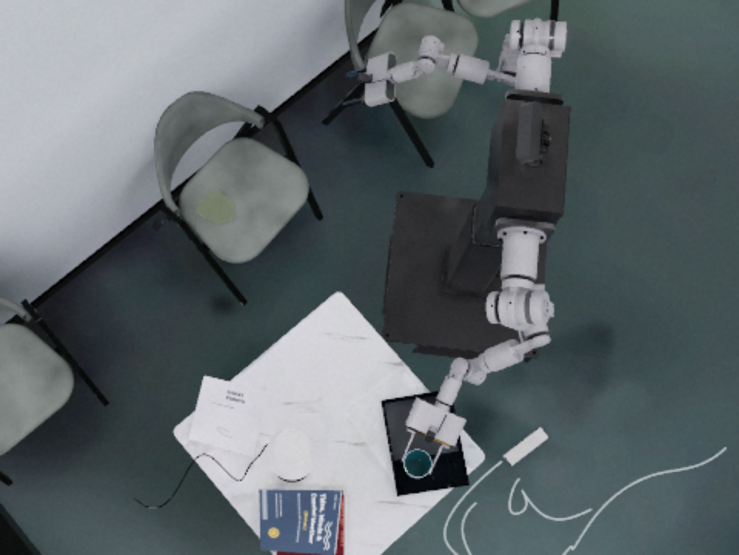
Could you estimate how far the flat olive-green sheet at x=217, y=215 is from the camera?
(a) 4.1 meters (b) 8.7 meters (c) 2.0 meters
a

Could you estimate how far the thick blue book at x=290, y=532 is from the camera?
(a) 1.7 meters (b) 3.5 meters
b

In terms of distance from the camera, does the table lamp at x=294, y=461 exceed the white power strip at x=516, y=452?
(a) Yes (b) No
b

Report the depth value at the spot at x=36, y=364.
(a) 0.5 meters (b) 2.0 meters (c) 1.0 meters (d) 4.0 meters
d

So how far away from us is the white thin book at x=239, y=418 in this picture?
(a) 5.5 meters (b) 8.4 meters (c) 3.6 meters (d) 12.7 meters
c

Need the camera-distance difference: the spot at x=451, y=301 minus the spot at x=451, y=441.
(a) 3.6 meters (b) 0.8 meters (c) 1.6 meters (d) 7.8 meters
b

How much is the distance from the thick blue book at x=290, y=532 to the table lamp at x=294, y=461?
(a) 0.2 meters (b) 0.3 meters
b

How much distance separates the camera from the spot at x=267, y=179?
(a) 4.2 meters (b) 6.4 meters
a

